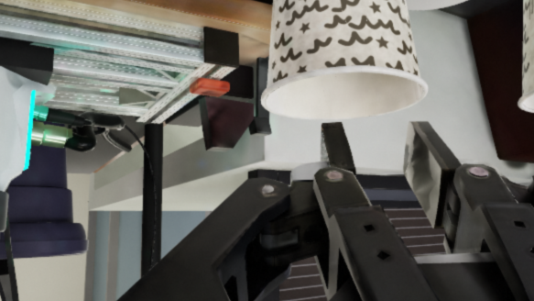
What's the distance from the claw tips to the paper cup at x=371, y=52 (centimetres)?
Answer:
~5.0 cm
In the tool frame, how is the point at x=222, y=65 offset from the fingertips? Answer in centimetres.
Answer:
left 8.6 cm; down 5.5 cm; forward 30.8 cm
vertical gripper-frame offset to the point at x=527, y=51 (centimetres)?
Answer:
up 1.2 cm
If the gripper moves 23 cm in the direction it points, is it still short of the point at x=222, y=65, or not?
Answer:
yes
